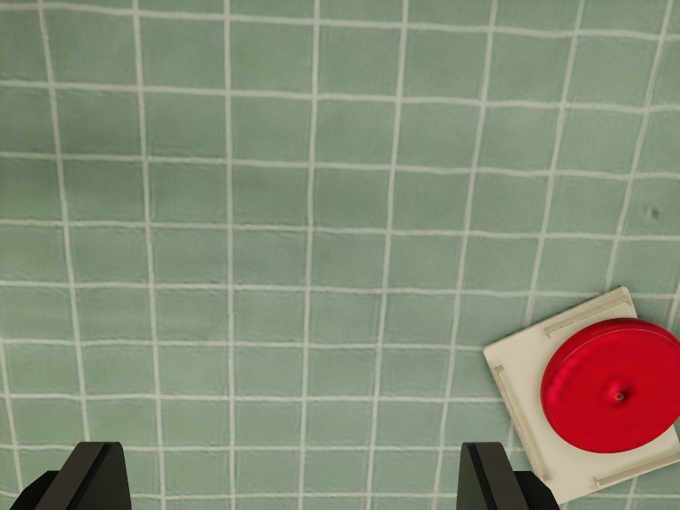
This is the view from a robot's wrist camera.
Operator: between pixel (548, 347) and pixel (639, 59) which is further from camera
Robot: Pixel (548, 347)
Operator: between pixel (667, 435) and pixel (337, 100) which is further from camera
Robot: Pixel (667, 435)
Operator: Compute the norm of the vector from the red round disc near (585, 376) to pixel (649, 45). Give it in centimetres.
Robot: 20.1 cm
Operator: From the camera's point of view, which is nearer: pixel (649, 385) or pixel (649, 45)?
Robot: Pixel (649, 45)
